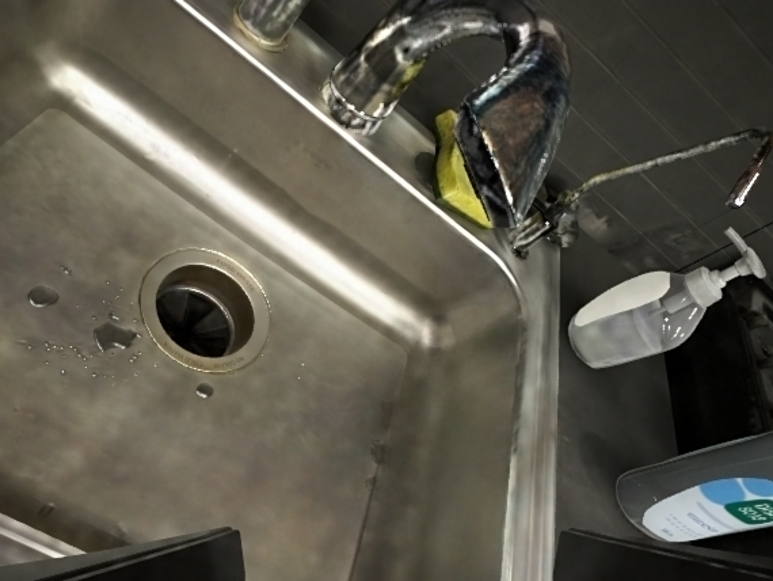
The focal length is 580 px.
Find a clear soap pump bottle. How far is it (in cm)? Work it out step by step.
Pixel: (642, 319)
Edge pixels: (575, 352), (690, 294)
Span in the image = √((690 - 575)² + (352 - 294)²) = 129 px
Actual span ≈ 11.2 cm
Distance from the camera = focal length · actual span / span in the image = 580 · 11.2 / 129 = 50.4 cm
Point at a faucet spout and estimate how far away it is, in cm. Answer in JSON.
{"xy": [506, 116], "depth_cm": 23.2}
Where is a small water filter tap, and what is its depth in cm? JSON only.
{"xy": [539, 231], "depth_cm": 55.7}
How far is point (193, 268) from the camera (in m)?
0.52
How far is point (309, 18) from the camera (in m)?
0.55
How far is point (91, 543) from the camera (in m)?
0.36
